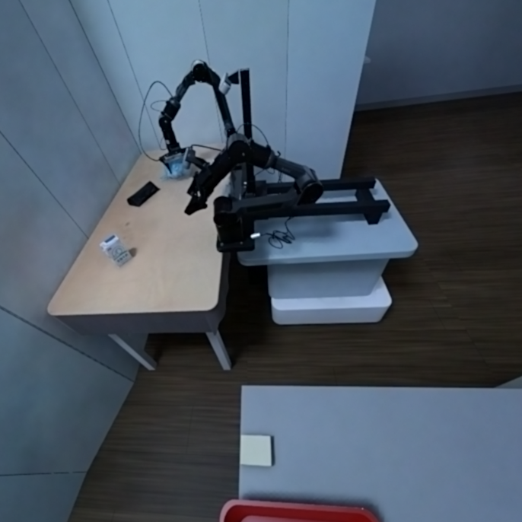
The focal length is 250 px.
the small cream block at [249, 448] camera distance = 52 cm
width of the small cream block at [249, 448] = 6 cm
